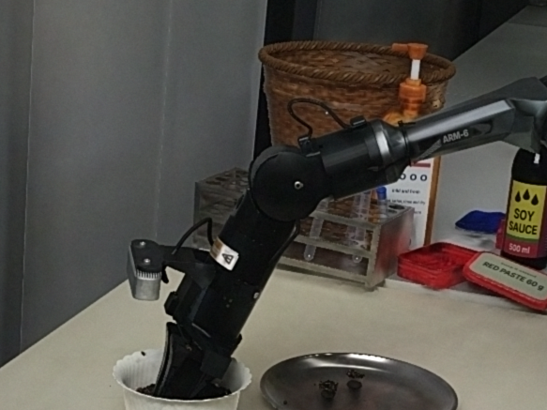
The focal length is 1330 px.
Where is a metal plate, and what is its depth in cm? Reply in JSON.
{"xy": [402, 409], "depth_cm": 135.7}
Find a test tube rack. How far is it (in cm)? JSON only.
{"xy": [331, 259], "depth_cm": 174.4}
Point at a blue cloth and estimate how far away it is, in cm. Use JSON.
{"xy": [485, 220], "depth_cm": 196.9}
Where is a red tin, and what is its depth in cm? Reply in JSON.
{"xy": [438, 269], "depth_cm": 169.3}
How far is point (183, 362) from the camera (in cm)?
117.3
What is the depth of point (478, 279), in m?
1.678
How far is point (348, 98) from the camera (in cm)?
178.1
